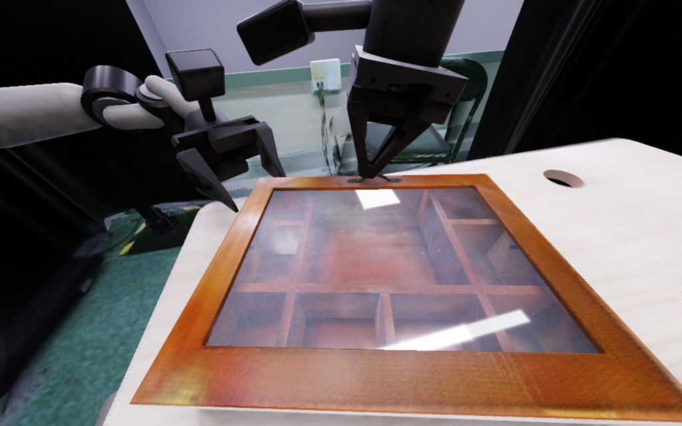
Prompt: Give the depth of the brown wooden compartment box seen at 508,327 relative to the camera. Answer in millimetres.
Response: Maybe 116 mm.

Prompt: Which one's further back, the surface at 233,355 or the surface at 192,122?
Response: The surface at 192,122 sits farther back.

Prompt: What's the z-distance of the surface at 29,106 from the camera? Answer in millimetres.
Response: The camera is 232 mm from the surface at 29,106.

